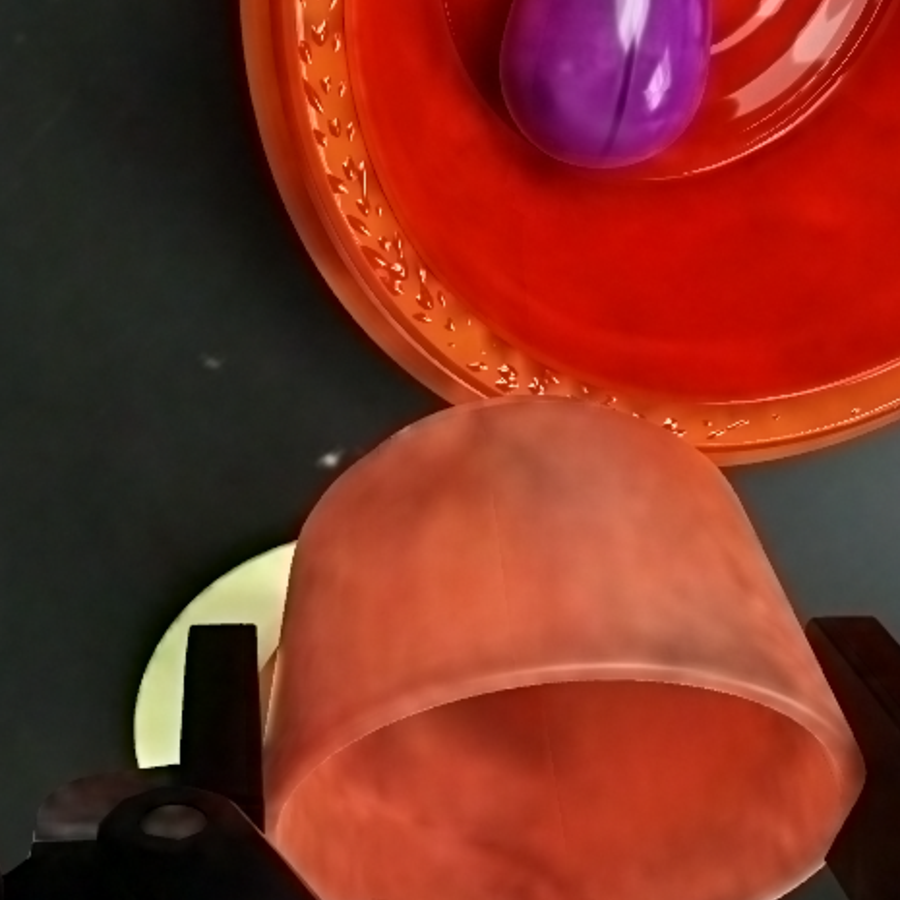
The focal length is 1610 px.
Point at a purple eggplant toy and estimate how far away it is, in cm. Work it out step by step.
Location: (630, 24)
Endpoints: (513, 2), (711, 11)
Apparent size = √((711 − 513)² + (11 − 2)²) = 198 px
Real size ≈ 3.4 cm
Depth = focal length × real size ÷ apparent size = 1610 × 3.4 ÷ 198 = 27.6 cm
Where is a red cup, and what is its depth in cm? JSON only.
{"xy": [508, 713], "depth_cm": 19.3}
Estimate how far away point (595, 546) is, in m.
0.143
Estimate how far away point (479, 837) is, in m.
0.185
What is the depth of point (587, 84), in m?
0.277
